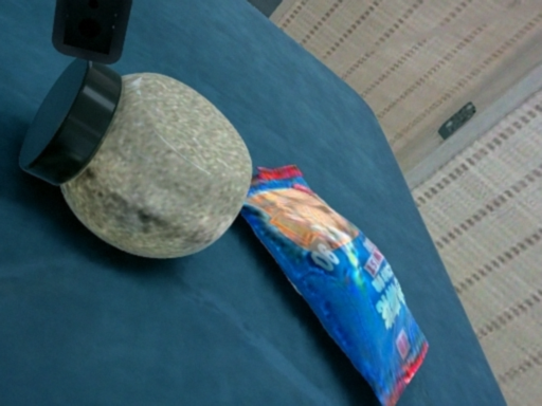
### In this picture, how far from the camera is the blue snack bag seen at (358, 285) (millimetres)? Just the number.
378

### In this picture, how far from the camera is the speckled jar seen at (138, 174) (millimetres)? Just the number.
264

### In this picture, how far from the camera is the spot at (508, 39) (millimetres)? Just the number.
857

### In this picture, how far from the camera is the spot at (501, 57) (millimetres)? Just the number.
858

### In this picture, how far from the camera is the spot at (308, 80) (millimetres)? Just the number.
755

